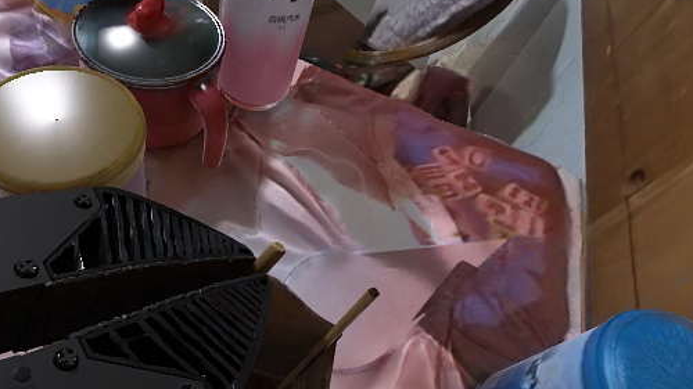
> distance the dark pot lid at (178,42) and the wooden chopstick at (259,263)
Roughly 409 millimetres.
> Tell me which of the red cooking pot at (169,119) and the wooden chopstick at (259,263) is more distant from the lens.
the red cooking pot
> Give me the depth of the dark pot lid at (178,42).
477 millimetres, roughly.
> For the log: distance between pixel (681,352) and the red cooking pot at (169,119)?
Straight line: 485 millimetres.
> Between pixel (128,370) and pixel (29,345), what's the distance?
33 millimetres or so.
> Could you figure out which of pixel (29,345) and pixel (162,32) is farther away?
That would be pixel (162,32).
